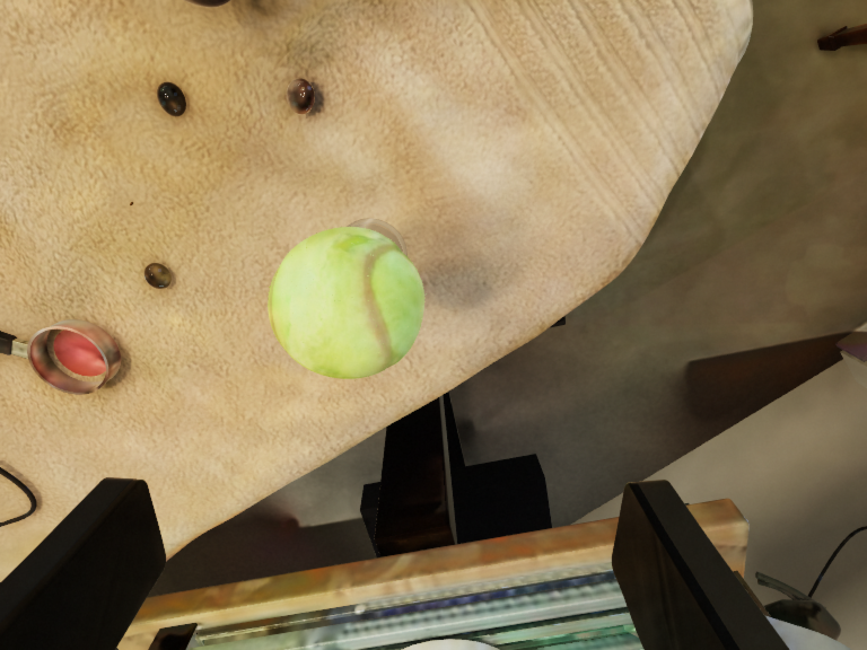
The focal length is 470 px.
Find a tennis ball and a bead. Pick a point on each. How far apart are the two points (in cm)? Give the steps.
Tennis ball: at (349, 304), depth ≈ 16.6 cm
Bead: at (298, 96), depth ≈ 23.0 cm
Gap in the image plane ≈ 11.2 cm
Depth gap = 23.0 - 16.6 = 6.4 cm
Distance = sqrt(gap in the image plane^2 + depth gap^2) = sqrt(11.2^2 + 6.4^2) = 12.9 cm
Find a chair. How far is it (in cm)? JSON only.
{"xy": [842, 38], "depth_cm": 87.7}
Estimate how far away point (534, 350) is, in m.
1.191
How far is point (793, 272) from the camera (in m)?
1.124
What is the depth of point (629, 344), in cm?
119.1
